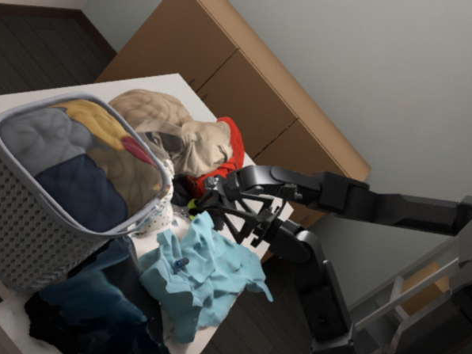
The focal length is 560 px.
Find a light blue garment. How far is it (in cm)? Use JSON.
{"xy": [167, 283], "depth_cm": 116.0}
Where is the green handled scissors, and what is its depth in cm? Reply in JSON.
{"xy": [186, 208], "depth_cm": 150.7}
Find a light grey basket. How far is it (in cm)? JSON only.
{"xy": [58, 268], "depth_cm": 94.1}
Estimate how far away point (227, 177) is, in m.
1.490
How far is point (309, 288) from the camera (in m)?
1.130
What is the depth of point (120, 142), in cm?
103.9
